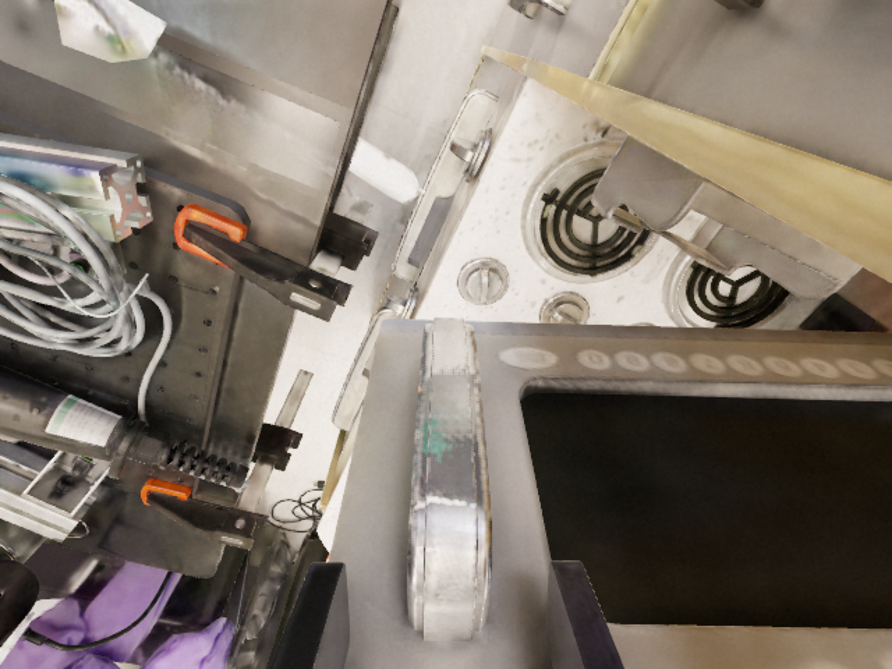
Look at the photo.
- Report the horizontal and vertical correction that brings the gripper in line with the coiled grey cable at pixel (x=74, y=232). In metres, please.
- left 0.179 m, then up 0.065 m
- Relative to the hand, does the stove knob at pixel (x=484, y=286) fall on the left or right?
- right
- fingers to the spot at (x=365, y=56) how far
In metres, please.
- 0.254 m
- What's the horizontal offset of the spot at (x=655, y=89) from the tool tip in this view? In metres, please.
- right 0.076 m
